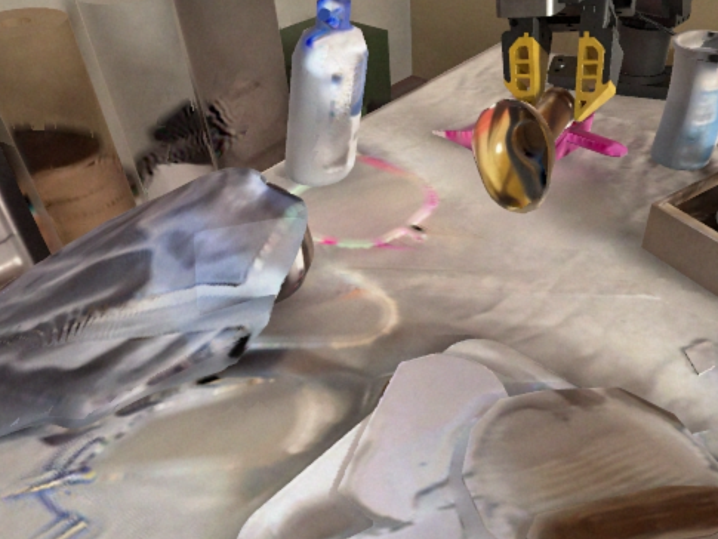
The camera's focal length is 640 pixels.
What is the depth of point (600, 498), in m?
0.315
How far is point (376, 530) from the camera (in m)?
0.305
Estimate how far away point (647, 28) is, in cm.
68.7
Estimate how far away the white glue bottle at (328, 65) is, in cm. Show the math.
Actual size ≈ 6.0 cm
Opposite edges: (292, 62), (365, 70)
Size in pixels = √((365 − 292)² + (70 − 62)²) = 73 px
Depth = focal length × actual size ÷ size in pixels = 640 × 6.0 ÷ 73 = 52.6 cm
